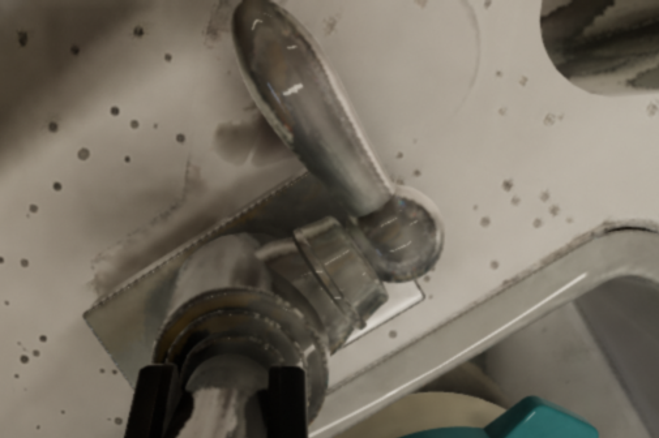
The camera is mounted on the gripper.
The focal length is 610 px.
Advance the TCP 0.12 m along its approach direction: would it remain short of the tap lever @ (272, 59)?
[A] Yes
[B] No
B
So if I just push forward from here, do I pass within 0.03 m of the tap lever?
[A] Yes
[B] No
B
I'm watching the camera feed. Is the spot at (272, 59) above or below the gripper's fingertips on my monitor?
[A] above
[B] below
A
